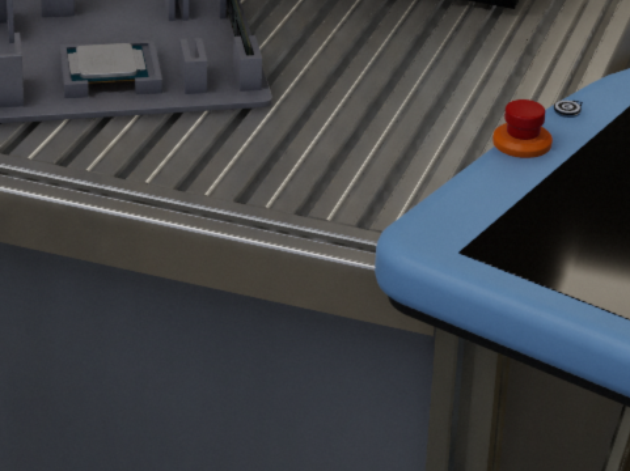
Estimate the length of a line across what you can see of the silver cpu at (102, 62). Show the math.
Physical size ≈ 5.1 cm
Endpoints: (69, 65), (145, 60)
Size in the image = √((145 - 69)² + (65 - 60)²) = 76 px
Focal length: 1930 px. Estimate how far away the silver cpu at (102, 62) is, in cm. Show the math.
Depth = focal length · physical size / size in the image = 1930 · 5.1 / 76 = 129.5 cm
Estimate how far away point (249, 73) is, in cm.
131.1
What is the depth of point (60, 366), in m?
1.262
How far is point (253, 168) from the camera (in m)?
1.237
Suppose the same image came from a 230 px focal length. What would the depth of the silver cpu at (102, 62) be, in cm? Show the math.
Depth = focal length · physical size / size in the image = 230 · 5.1 / 76 = 15.4 cm
